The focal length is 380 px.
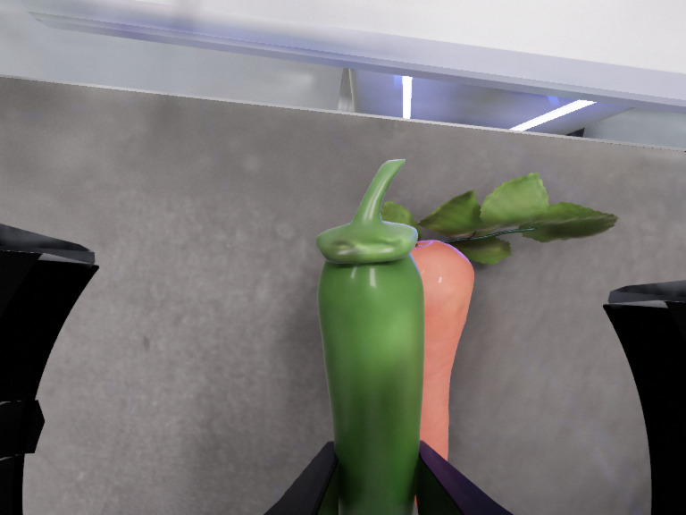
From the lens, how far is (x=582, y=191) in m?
0.179

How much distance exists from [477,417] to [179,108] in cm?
21.4

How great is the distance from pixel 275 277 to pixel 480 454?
140mm

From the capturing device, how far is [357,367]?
9.4 centimetres

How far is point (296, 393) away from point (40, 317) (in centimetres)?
19.7

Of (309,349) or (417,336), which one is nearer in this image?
(417,336)

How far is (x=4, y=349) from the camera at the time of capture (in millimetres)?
14

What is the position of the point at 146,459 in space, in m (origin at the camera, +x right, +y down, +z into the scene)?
(-0.107, 0.110, 0.207)

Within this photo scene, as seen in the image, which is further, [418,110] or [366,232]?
[418,110]

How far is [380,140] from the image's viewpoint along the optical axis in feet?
0.593

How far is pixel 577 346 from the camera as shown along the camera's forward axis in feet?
0.616

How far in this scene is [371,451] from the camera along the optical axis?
0.101 meters

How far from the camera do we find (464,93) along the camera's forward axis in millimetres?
549

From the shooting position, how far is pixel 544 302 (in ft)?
0.610

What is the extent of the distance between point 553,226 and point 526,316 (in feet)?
0.185

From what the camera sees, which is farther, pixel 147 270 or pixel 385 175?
pixel 147 270

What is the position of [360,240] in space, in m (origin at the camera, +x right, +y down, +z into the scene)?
(0.004, -0.004, 0.089)

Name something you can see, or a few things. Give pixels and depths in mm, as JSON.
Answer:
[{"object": "long green vegetable", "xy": [362, 303], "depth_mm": 89}]
